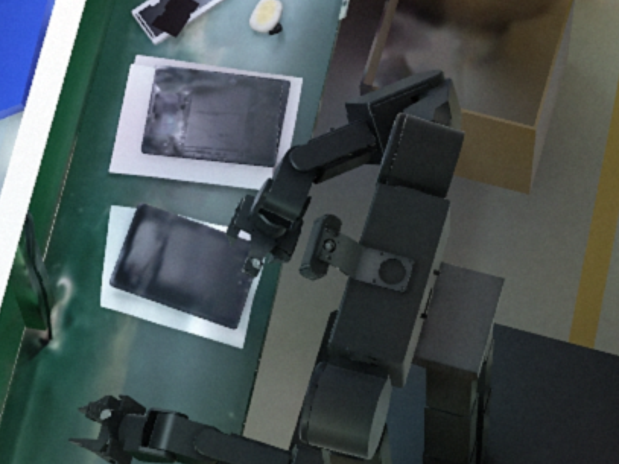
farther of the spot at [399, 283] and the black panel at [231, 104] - The black panel at [231, 104].
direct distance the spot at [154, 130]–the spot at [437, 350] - 2.6 feet.
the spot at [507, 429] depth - 15.4 feet.
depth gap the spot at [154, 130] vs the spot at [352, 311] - 2.1 feet.
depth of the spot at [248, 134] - 14.3 feet.
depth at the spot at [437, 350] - 12.5 feet.
